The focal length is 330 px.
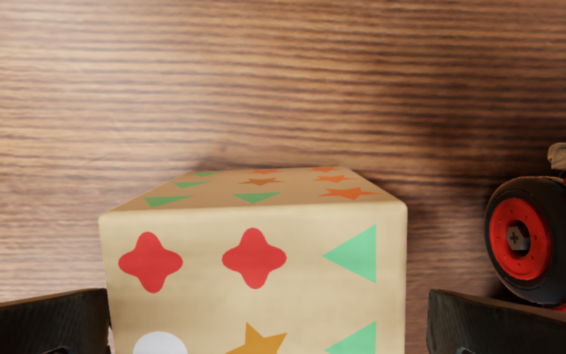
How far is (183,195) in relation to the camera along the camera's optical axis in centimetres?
6.2

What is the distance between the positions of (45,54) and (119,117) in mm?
27

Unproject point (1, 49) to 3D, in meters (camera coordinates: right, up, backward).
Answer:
(-0.082, 0.037, -0.095)

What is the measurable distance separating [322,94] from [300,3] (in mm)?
26

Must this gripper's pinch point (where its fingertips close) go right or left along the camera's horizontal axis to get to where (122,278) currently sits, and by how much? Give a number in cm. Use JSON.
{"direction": "left", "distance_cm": 2.2}

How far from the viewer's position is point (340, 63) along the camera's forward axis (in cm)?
9.6

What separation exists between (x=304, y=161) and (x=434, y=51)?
0.050 metres

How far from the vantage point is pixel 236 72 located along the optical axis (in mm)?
96

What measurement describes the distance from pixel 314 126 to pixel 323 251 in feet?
0.178

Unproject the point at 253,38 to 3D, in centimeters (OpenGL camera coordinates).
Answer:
(-0.8, 4.0, -9.5)

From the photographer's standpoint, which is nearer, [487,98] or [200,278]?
[200,278]

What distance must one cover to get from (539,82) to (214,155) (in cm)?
10.0

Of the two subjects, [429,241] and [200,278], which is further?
[429,241]

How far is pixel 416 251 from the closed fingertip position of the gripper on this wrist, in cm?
5.6

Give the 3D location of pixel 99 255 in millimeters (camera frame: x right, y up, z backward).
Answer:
(-59, -25, -104)

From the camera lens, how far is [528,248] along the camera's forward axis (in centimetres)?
8.4

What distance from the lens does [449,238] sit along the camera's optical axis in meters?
0.104

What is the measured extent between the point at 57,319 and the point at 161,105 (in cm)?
6.2

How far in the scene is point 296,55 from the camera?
0.313 ft

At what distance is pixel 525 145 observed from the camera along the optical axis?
100mm

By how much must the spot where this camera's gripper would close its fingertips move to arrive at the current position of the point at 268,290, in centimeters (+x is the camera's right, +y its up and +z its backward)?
(0.1, 1.3, 2.1)

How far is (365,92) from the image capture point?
97 millimetres

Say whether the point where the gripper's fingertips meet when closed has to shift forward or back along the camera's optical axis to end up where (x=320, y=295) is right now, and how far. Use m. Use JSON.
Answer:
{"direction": "back", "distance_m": 0.021}

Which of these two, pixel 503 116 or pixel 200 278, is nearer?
pixel 200 278

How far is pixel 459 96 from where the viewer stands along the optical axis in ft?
0.319
